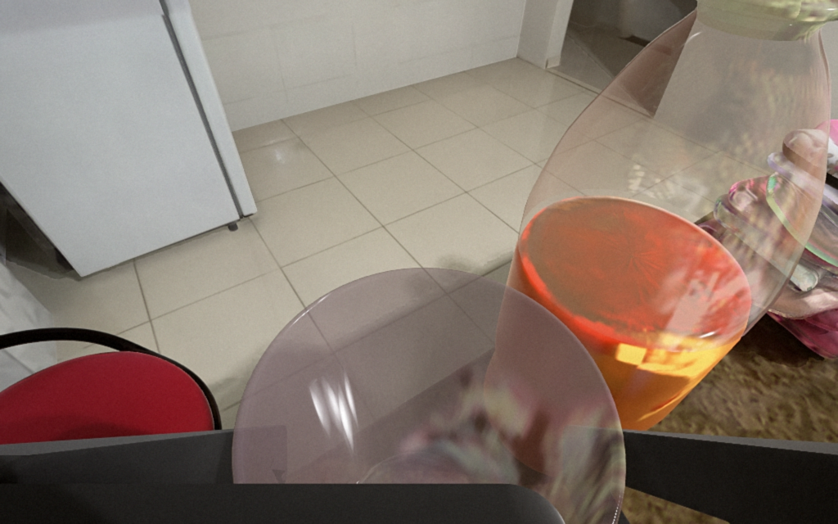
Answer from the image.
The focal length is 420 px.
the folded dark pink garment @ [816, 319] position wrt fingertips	Right 23.4 cm, up 1.0 cm, forward 13.8 cm
